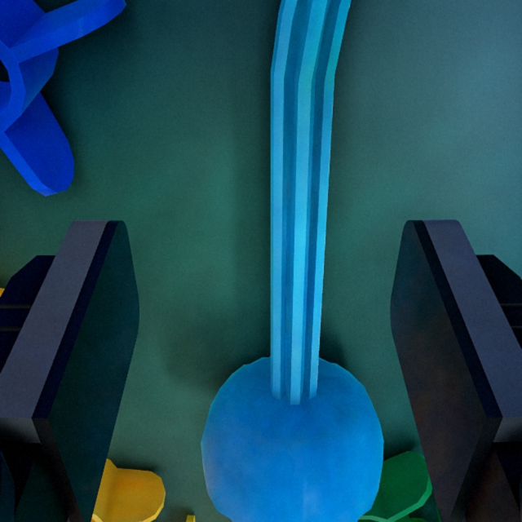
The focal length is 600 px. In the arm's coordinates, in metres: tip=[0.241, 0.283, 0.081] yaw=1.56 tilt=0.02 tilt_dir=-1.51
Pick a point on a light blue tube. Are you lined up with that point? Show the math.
Light blue tube: at (264, 464)
Where the gripper would land: (269, 139)
Offset right in the picture ≈ 0.000 m
Offset up in the picture ≈ -0.059 m
Picture right, in the arm's axes = (cos(yaw), sin(yaw)) = (cos(1.56), sin(1.56)) = (0.011, 1.000)
Picture up, in the arm's axes = (-sin(yaw), cos(yaw)) = (-1.000, 0.011)
Move = offset right × picture right + offset up × picture up = 0.000 × (0.011, 1.000) + (-0.059) × (-1.000, 0.011) = (0.059, -0.001) m
New position = tip + move = (0.241, 0.283) + (0.059, -0.001) = (0.300, 0.282) m
Distance to move = √(0.059² + (-0.001)²) = 0.059 m
Lined up (within 0.02 m)? 0.059 ≥ 0.02, so no
